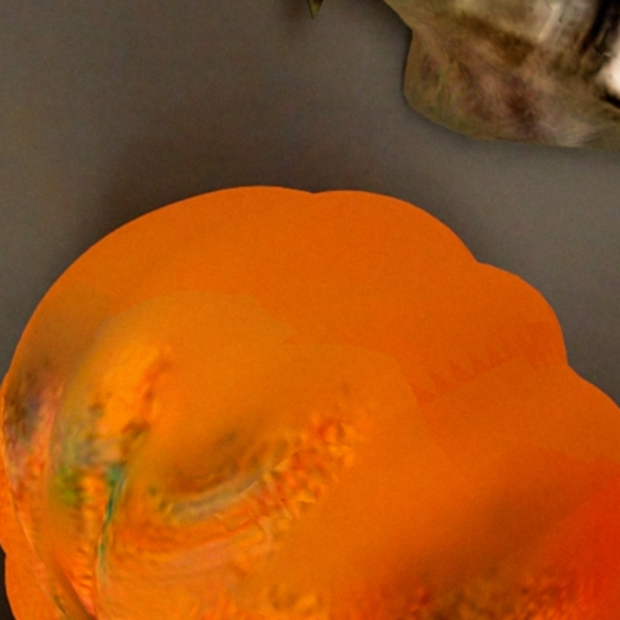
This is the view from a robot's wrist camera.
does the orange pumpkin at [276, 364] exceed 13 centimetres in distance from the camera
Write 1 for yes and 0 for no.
0

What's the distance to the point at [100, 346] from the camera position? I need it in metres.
~0.101 metres

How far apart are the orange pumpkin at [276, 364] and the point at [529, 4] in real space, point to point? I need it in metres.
~0.066 metres

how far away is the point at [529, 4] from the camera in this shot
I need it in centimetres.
~13.4 centimetres

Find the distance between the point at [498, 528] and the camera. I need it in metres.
~0.090 metres

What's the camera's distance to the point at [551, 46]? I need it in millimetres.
~136 millimetres

